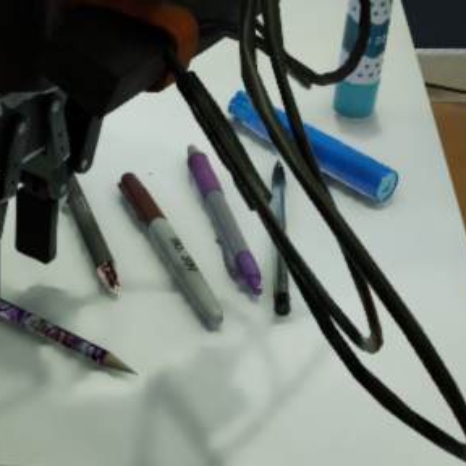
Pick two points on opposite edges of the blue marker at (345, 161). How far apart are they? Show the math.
Physical span ≈ 2.0 cm
Edges: (336, 178), (352, 149)
Span in the image = √((352 − 336)² + (178 − 149)²) = 33 px
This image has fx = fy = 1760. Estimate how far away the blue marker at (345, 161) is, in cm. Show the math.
Depth = focal length × physical span ÷ span in the image = 1760 × 2.0 ÷ 33 = 106.7 cm
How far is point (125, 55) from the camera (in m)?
0.718
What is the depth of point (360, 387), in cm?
87.4
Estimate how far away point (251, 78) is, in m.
0.547
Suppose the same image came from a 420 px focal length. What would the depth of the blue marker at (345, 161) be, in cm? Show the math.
Depth = focal length × physical span ÷ span in the image = 420 × 2.0 ÷ 33 = 25.5 cm
